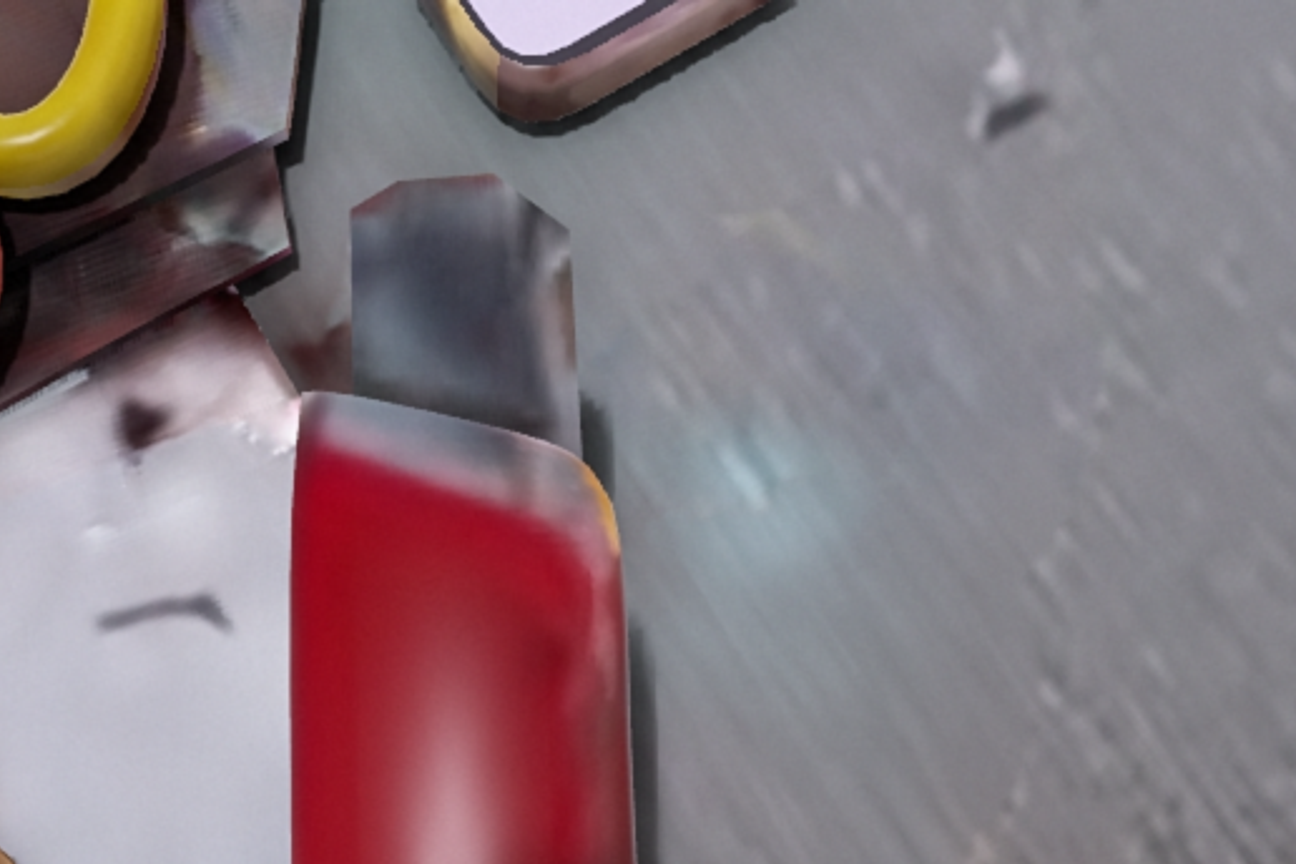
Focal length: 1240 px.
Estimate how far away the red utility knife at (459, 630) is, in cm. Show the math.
True size ≈ 3.0 cm
Endpoints: (289, 635), (627, 627)
Size in the image = √((627 - 289)² + (635 - 627)²) = 338 px
Depth = focal length · true size / size in the image = 1240 · 3.0 / 338 = 11.0 cm
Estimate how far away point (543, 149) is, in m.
0.178
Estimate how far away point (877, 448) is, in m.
0.165
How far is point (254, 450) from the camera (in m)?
0.168
